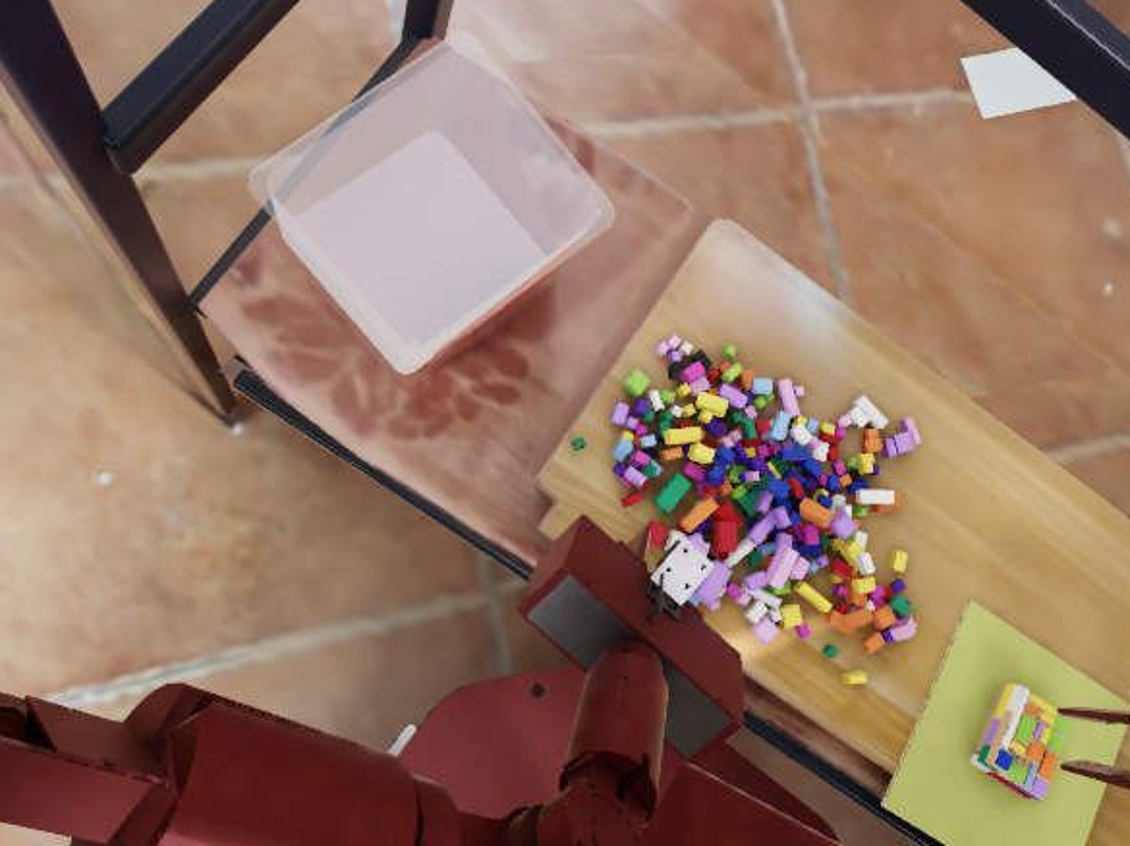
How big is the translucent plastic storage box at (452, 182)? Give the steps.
Real size ≈ 20.5 cm
Edge pixels: (320, 282), (540, 117)
Apparent size = √((540 − 320)² + (282 − 117)²) = 275 px
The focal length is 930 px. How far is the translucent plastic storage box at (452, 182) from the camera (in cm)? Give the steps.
Distance = focal length × real size / apparent size = 930 × 20.5 / 275 = 69.3 cm
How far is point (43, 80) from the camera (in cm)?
36.6
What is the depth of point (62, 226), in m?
1.130
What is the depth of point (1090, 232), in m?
1.557
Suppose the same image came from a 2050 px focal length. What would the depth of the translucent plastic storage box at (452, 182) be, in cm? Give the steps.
Distance = focal length × real size / apparent size = 2050 × 20.5 / 275 = 152.8 cm
